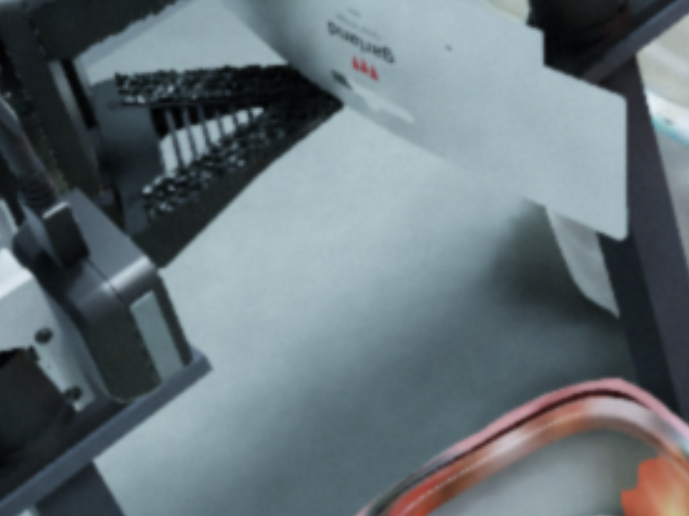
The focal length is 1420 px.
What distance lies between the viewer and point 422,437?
4.330 ft

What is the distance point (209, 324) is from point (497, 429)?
0.68 meters

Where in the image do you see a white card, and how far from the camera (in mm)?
(306, 18), 397 mm

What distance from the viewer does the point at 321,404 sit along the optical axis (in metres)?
1.40

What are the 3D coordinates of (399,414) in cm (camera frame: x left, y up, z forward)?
(-5.1, -14.7, 135.4)

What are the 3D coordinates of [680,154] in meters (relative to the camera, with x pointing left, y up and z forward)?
(-0.263, 0.082, 1.130)

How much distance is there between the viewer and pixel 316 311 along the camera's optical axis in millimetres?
1521

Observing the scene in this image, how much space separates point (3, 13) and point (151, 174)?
8.8 cm

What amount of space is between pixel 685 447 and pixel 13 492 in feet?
1.28

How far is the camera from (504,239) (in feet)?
4.98

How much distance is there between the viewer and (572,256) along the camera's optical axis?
4.353ft

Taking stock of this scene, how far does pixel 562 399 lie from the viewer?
3.145 feet

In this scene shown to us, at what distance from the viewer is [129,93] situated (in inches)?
17.07

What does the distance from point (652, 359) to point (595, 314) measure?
24.7 centimetres

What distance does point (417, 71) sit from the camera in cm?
37.3
